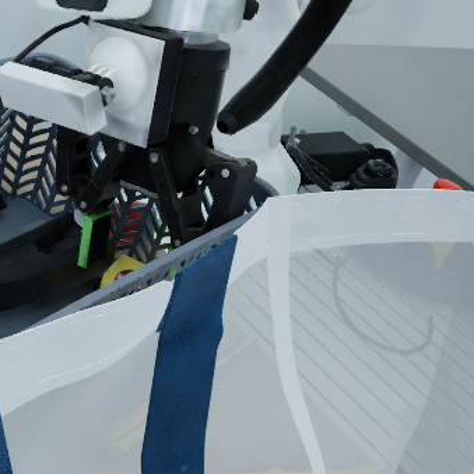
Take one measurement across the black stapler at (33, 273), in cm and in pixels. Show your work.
Actual span ≈ 4.9 cm
Opposite edges: (16, 236), (45, 298)
Span in pixels = √((45 − 16)² + (298 − 236)²) = 68 px
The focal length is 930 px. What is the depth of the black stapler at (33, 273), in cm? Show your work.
Distance = focal length × actual span ÷ span in pixels = 930 × 4.9 ÷ 68 = 67.0 cm
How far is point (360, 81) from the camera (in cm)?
141.1
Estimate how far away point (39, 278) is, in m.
0.629
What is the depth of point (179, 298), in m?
0.328
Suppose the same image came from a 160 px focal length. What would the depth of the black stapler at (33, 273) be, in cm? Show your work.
Distance = focal length × actual span ÷ span in pixels = 160 × 4.9 ÷ 68 = 11.5 cm
